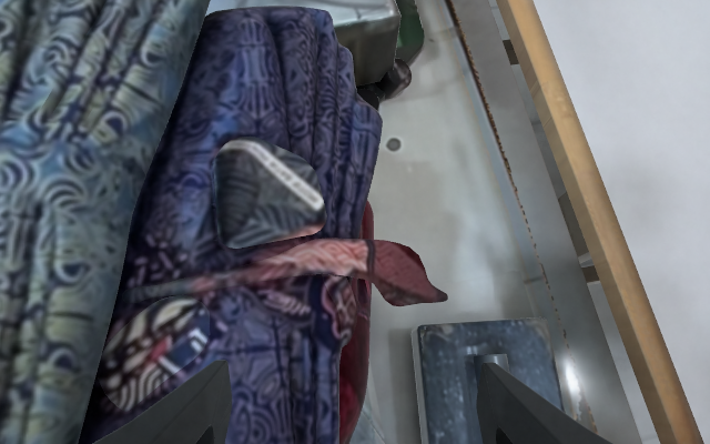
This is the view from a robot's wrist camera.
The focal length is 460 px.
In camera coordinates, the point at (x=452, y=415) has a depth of 32 cm.
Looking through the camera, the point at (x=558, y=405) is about 33 cm away.
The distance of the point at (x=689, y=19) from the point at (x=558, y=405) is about 31 cm.
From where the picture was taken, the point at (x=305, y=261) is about 20 cm away.
